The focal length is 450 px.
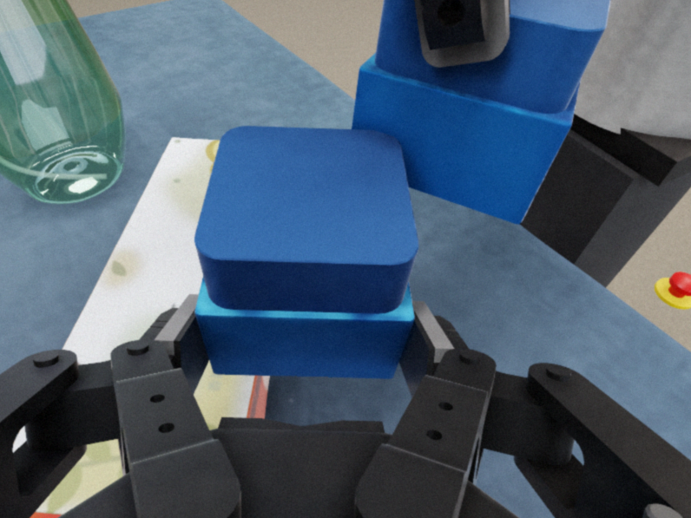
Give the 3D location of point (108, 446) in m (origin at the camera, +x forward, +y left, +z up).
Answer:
(0.173, 0.093, -0.073)

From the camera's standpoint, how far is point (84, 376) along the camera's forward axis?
10.1 centimetres

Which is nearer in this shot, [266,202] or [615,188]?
[266,202]

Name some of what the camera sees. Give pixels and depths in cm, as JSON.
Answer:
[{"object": "blue box", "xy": [272, 206], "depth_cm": 12.4}]

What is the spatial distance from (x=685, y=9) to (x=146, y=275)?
1.315ft

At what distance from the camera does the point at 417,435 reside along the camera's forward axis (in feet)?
0.243

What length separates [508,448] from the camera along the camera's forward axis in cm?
10.7

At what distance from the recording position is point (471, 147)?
0.141m

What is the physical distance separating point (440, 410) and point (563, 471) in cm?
4.4

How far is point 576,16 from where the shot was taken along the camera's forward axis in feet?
0.390

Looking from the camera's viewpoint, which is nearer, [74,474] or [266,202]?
[266,202]

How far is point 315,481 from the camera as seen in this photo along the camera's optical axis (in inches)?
2.79

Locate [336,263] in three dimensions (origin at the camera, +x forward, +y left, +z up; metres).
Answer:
(0.113, 0.003, -0.001)

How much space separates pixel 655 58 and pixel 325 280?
1.214ft

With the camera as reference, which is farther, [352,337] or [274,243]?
[352,337]

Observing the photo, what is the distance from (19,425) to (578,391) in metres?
0.112

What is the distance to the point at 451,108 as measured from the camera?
0.444 ft

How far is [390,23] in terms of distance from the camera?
0.130 meters
